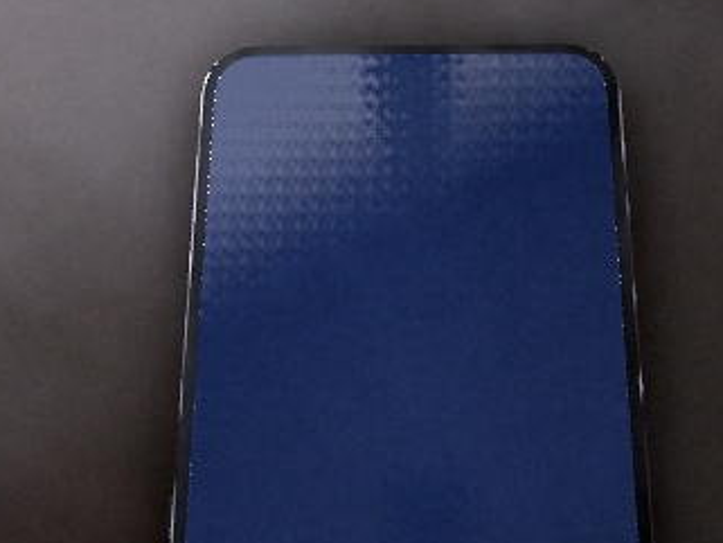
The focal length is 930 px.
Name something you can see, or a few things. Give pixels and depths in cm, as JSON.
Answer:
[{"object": "blue phone", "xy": [361, 422], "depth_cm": 14.8}]

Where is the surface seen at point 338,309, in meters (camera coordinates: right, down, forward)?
(-0.003, 0.006, 0.153)

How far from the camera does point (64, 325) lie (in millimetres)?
166

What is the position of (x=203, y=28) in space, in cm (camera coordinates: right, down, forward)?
(-3.0, -4.7, 17.8)

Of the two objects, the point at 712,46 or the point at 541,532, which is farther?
the point at 712,46

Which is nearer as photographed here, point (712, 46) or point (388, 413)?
point (388, 413)

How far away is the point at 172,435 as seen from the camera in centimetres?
16.0

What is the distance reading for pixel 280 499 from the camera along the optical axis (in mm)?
147

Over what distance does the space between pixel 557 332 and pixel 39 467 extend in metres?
0.088

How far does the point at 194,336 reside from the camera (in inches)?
6.06

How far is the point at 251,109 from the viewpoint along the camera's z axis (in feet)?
0.534

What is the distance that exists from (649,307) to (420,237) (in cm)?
4.2

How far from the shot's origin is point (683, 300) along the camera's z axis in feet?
0.518

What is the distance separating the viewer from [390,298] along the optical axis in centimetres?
15.3

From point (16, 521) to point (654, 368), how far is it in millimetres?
108

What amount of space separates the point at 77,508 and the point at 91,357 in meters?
0.025

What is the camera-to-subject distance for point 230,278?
156mm
